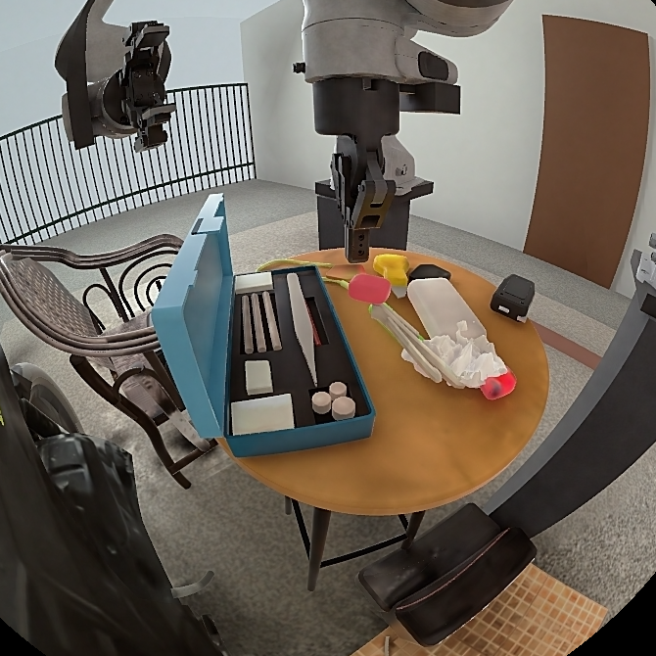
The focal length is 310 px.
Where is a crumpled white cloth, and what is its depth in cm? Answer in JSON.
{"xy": [453, 345], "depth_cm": 19.7}
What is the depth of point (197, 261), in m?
0.136
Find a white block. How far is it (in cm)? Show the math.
Location: (245, 282)
Opposite edges: (235, 285), (272, 280)
Size in pixels = sqrt((272 - 235)**2 + (285 - 280)**2) = 37 px
Physical size ~ 3.4 cm
Distance from the camera = focal length * physical size / size in pixels = 310 * 3.4 / 37 = 28.5 cm
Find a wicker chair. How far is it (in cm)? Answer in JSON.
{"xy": [143, 391], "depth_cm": 72.3}
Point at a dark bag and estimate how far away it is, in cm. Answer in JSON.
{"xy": [424, 604], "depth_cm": 33.5}
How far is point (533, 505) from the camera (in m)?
0.418
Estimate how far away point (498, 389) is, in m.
0.163
